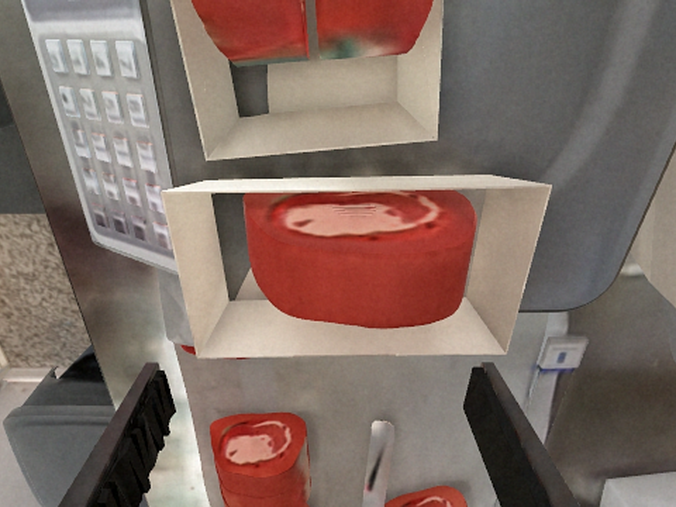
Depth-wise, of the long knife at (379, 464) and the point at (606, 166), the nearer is the point at (606, 166).
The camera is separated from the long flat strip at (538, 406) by 41 cm.
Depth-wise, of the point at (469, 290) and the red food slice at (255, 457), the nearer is the point at (469, 290).
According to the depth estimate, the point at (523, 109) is 18 cm from the camera.
